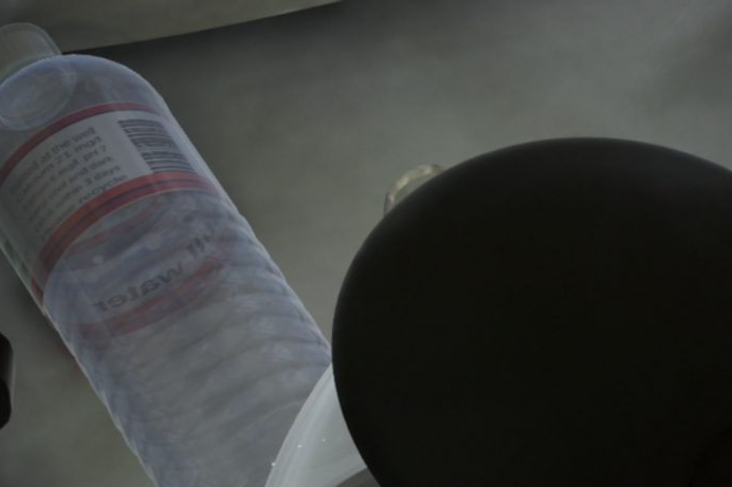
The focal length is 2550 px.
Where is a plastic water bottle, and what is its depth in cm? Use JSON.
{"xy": [154, 240], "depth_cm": 70.6}
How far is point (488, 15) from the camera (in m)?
0.848
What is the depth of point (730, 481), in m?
0.491
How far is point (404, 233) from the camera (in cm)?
53.2
